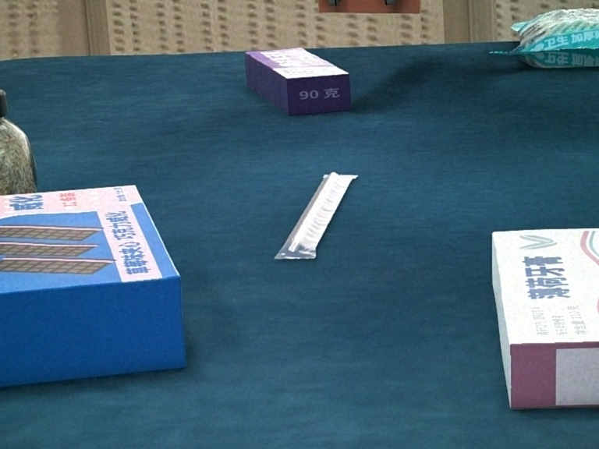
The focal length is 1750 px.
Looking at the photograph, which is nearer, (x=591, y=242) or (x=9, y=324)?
(x=9, y=324)

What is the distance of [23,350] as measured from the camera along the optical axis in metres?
0.79

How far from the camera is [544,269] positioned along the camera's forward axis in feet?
2.75

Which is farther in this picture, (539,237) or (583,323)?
(539,237)

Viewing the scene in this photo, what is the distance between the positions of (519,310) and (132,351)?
17.8 cm

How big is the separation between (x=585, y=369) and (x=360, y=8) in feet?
2.66

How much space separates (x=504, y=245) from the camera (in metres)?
0.89

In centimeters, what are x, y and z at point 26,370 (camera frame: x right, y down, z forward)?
(-12.4, 6.7, 79.6)

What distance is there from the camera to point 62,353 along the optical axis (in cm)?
79.8

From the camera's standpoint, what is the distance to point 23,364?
0.80 metres

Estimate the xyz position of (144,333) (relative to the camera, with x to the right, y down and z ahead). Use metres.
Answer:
(-0.071, 0.050, 0.803)

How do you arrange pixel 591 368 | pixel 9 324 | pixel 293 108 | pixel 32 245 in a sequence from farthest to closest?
pixel 293 108 > pixel 32 245 > pixel 9 324 > pixel 591 368

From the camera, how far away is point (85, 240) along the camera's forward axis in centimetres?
87.9

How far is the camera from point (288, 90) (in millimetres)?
1469

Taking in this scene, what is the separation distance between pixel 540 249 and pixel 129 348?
0.22 meters

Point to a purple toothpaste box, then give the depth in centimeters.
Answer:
(298,84), 147.0 centimeters

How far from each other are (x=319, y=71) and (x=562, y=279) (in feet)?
2.31

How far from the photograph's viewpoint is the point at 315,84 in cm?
147.3
